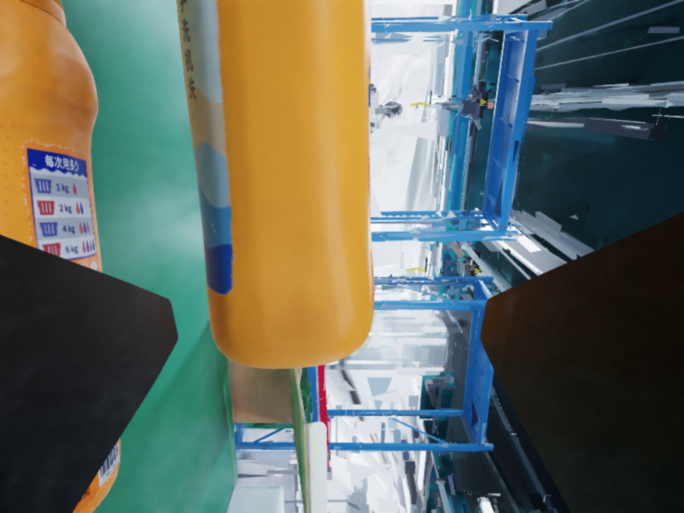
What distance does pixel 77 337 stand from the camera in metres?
0.066

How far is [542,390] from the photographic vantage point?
7.3 cm

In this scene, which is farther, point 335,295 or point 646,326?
point 335,295

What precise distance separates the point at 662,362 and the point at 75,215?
22.8cm

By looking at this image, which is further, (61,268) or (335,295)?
(335,295)

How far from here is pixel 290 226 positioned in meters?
0.139

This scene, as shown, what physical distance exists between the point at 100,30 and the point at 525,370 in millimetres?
397

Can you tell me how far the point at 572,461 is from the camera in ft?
0.212

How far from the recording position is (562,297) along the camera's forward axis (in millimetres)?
66

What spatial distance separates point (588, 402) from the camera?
0.060m

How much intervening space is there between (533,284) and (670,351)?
2.9 centimetres

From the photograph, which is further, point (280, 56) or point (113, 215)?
point (113, 215)

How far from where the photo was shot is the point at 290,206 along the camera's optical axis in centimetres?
13.7

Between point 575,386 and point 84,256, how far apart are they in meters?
0.217

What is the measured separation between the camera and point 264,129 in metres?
0.127

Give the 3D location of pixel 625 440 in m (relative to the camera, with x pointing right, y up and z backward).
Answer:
(0.036, -0.023, -0.053)

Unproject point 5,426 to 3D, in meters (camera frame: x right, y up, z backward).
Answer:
(-0.042, -0.021, -0.053)
